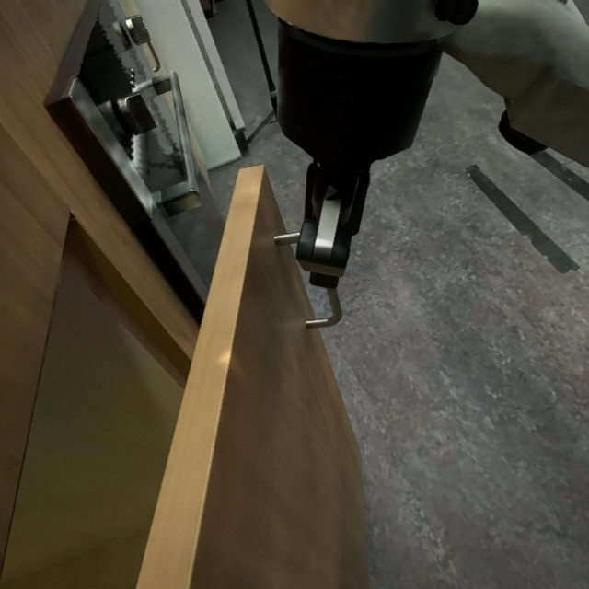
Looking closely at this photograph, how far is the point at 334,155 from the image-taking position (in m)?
0.192

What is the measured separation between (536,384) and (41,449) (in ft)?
2.766

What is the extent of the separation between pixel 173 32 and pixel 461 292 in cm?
119.9

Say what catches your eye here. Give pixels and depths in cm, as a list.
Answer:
- light stand (274, 103): 164.7 cm
- cabinet door (272, 475): 22.1 cm

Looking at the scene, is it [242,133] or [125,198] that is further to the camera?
[242,133]

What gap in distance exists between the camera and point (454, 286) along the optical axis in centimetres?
101.1

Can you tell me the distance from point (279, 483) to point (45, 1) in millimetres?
510

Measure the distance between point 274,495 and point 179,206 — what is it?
0.369 m

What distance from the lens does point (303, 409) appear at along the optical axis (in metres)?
0.311

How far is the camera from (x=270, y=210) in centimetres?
28.5

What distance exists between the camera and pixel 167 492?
0.489ft

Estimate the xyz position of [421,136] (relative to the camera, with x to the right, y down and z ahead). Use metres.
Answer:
(0.459, -0.573, 1.475)

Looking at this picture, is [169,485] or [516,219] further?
[516,219]

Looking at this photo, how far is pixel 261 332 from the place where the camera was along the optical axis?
23.2 centimetres

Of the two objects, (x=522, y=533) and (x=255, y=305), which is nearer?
(x=255, y=305)

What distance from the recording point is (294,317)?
1.055 feet

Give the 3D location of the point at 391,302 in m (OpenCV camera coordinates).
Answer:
(0.245, 0.020, 1.026)

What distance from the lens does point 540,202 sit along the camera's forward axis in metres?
1.126
